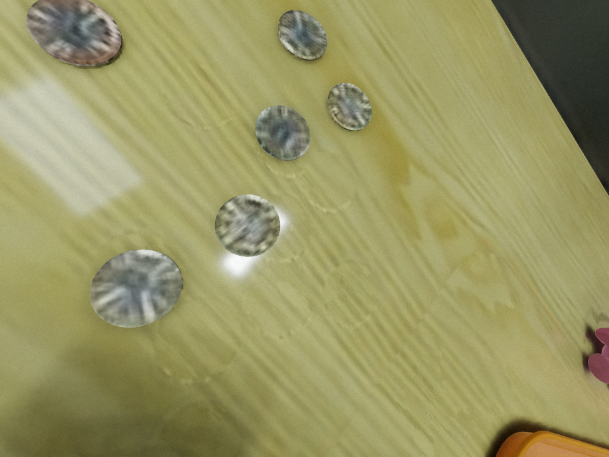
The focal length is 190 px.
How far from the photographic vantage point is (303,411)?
0.077m

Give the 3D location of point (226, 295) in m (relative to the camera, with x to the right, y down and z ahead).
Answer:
(-0.030, 0.026, 0.074)

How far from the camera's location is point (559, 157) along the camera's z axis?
0.519 feet

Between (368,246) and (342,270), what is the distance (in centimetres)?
1.8

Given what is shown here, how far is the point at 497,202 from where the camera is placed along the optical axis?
0.128 metres

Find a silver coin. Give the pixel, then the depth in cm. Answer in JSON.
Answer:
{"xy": [116, 292], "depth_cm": 6.2}

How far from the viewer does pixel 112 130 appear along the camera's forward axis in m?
0.068

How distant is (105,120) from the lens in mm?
68

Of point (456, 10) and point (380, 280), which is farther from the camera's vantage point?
point (456, 10)

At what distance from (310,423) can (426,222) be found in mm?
109

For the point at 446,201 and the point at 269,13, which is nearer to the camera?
the point at 269,13

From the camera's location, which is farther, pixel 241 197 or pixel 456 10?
pixel 456 10

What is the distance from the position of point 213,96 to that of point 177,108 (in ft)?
0.050

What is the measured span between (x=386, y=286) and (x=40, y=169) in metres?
0.138

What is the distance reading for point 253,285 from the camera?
7.7 centimetres

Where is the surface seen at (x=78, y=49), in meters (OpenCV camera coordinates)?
(-0.079, -0.062, 0.066)

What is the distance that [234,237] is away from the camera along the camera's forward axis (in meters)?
0.075

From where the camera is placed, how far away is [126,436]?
61mm
